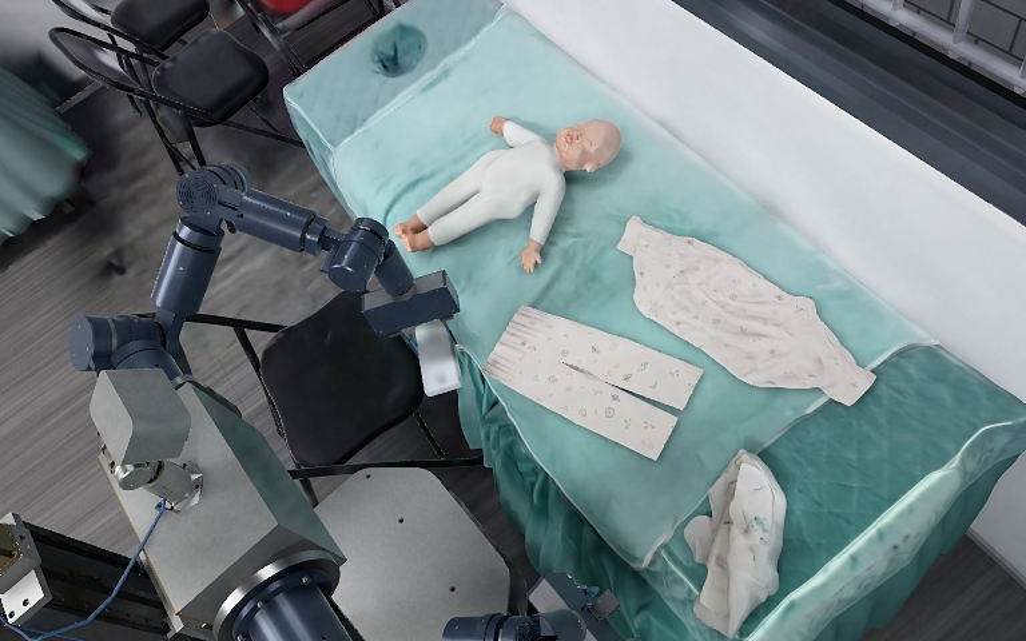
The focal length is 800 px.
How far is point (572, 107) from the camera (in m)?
1.83
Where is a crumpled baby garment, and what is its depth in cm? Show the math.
Location: (740, 528)
Endpoints: (724, 634), (742, 448)
Size in pixels = √((742 − 724)² + (634 − 448)²) = 187 px
Physical size ≈ 28.3 cm
Distance = focal length × physical size ÷ size in pixels = 800 × 28.3 ÷ 187 = 121.1 cm
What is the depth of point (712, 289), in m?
1.50
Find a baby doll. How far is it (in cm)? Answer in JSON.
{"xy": [539, 178], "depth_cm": 165.1}
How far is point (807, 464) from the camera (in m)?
1.31
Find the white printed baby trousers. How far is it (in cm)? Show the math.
Location: (575, 383)
Endpoints: (569, 419), (609, 334)
Size in pixels = √((609 − 569)² + (419 − 334)²) = 94 px
Physical size ≈ 18.3 cm
Distance = focal length × physical size ÷ size in pixels = 800 × 18.3 ÷ 94 = 155.7 cm
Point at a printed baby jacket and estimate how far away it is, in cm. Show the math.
Location: (743, 305)
Endpoints: (633, 260), (866, 389)
Size in pixels = √((866 − 633)² + (389 − 260)²) = 266 px
Physical size ≈ 48.5 cm
Distance = focal length × physical size ÷ size in pixels = 800 × 48.5 ÷ 266 = 145.9 cm
